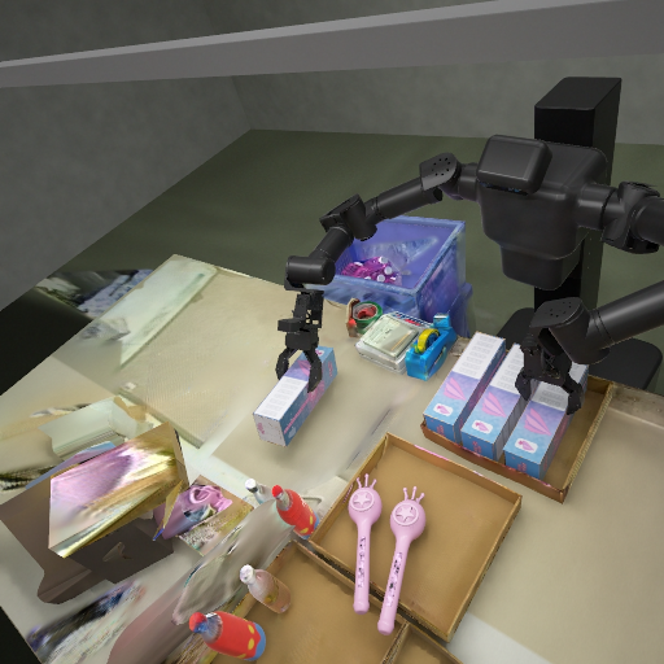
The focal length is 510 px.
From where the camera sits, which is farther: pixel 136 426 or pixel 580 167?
pixel 136 426

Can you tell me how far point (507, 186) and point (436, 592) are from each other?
90.9 centimetres

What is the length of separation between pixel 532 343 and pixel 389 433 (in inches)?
18.63

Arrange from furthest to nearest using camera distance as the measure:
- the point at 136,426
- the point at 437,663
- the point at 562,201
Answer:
the point at 136,426, the point at 562,201, the point at 437,663

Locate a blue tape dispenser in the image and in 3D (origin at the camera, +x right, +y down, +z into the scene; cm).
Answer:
(432, 341), at (29.6, 2.9, 151.2)

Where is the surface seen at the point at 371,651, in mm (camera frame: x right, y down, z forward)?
(81, 655, 1052)

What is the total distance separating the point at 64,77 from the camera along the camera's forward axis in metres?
0.70

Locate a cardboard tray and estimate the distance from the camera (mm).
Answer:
[566,461], 1231 mm

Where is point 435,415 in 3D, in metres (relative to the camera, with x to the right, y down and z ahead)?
(0.262, 0.212, 1.301)

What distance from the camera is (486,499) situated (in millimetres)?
1214

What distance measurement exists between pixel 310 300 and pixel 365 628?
788 mm

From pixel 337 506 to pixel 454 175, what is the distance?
905mm

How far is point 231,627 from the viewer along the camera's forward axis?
1.03 m

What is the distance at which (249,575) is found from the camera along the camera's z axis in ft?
3.45

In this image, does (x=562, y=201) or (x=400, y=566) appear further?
(x=562, y=201)

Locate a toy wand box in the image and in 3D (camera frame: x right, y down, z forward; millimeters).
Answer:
[271,414], at (-159, 217, 1351)

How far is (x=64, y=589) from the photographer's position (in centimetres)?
126.7

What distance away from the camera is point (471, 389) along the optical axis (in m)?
1.33

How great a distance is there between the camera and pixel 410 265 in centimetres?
215.0

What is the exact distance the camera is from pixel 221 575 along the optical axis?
1151 mm
